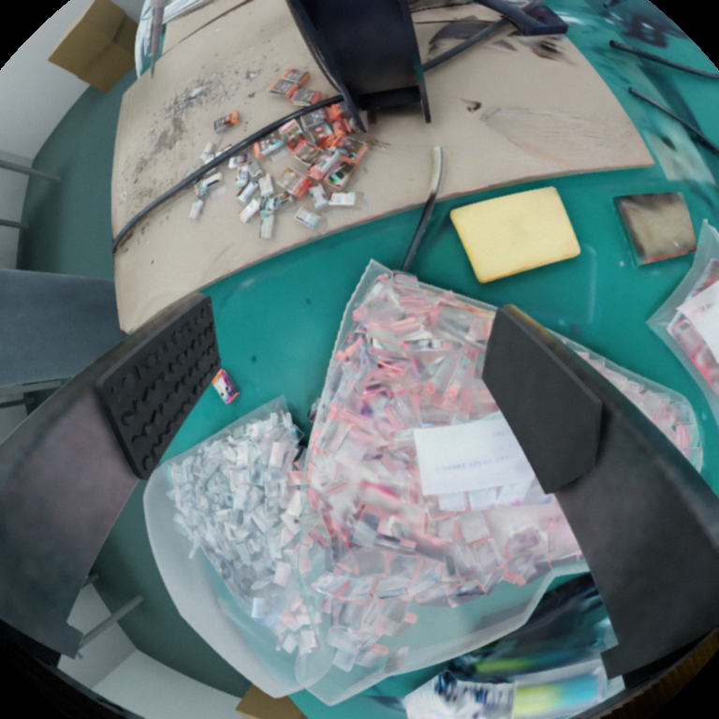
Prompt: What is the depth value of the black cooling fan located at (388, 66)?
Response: 94 mm from the camera.

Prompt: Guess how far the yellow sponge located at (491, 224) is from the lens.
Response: Somewhere near 142 mm.

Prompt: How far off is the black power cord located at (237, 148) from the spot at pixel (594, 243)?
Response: ~221 mm

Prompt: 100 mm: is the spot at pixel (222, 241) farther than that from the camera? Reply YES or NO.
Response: YES

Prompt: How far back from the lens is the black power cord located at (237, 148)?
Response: Roughly 163 mm.

